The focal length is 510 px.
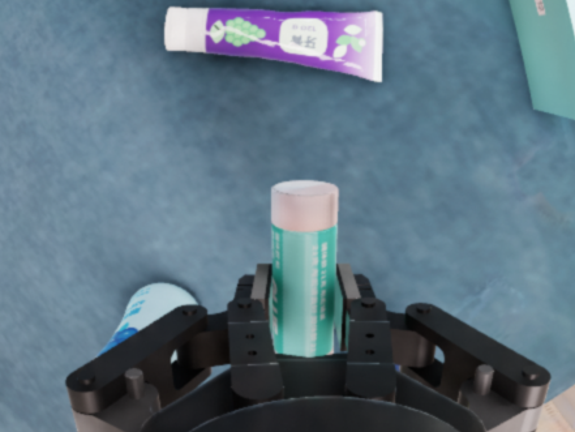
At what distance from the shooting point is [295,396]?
0.124m

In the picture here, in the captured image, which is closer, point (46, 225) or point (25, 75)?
point (25, 75)

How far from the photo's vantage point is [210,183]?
411 millimetres

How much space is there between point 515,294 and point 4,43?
50.9cm

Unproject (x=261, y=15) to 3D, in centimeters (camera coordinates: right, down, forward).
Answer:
(-1.9, -14.4, 34.8)

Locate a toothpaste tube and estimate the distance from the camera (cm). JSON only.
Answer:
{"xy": [347, 33], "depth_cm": 36.0}

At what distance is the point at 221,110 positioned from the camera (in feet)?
1.291

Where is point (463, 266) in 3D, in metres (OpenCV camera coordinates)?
(0.154, 0.047, 0.431)

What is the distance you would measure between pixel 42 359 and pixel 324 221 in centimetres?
40.7

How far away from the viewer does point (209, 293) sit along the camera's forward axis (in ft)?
1.439

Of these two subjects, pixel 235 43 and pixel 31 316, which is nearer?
pixel 235 43

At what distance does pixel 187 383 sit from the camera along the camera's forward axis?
15.9 cm

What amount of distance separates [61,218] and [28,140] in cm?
7.5

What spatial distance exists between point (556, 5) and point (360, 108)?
0.557 ft

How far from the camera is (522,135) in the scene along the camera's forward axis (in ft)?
1.303

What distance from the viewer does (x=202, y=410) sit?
0.118m

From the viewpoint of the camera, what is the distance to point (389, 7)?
369mm

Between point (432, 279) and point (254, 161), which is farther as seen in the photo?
point (432, 279)
